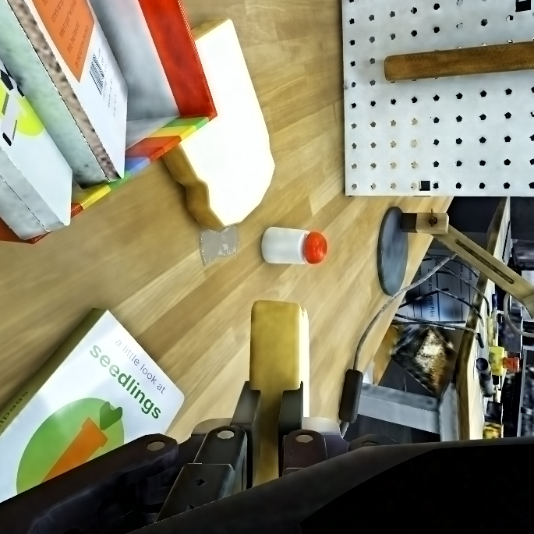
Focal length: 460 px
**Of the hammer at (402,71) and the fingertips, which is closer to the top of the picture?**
The hammer at (402,71).

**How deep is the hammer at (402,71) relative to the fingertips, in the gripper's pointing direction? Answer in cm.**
Roughly 33.3 cm.

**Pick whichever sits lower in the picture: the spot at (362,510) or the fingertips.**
The spot at (362,510).

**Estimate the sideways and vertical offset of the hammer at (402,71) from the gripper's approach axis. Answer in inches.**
Right 4.8 in and up 9.1 in.

